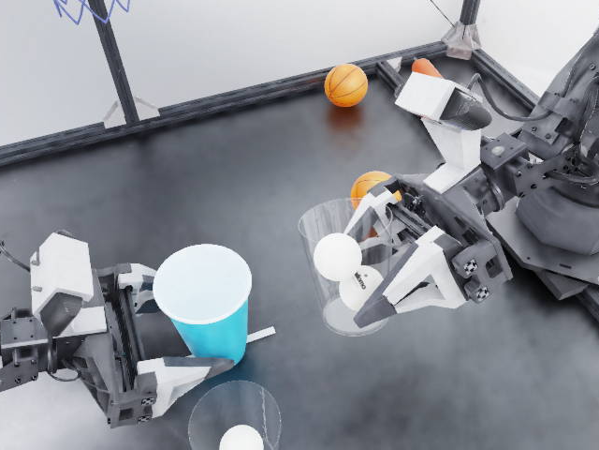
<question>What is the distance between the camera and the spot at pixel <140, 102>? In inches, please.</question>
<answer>32.5 in</answer>
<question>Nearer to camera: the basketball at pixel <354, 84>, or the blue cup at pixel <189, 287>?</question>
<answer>The blue cup</answer>
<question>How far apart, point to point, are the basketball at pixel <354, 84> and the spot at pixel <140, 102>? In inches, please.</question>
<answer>12.9 in</answer>
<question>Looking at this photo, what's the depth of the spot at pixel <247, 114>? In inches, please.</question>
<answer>34.0 in</answer>
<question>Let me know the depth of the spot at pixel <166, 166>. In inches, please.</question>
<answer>30.9 in</answer>
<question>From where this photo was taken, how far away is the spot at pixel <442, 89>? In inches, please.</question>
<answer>15.1 in</answer>
